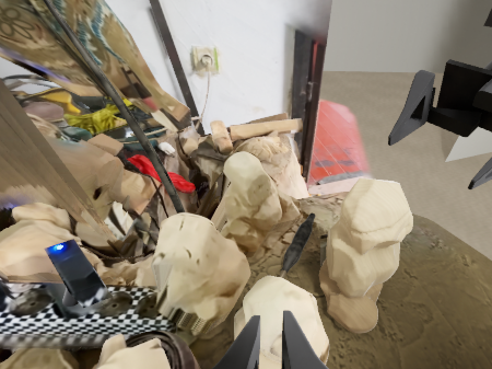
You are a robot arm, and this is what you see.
Edge to edge, the pale figurine at (367, 222) spans 8.2 cm.
Looking through the camera, the black electronic box at (83, 279) is about 28.7 cm away.
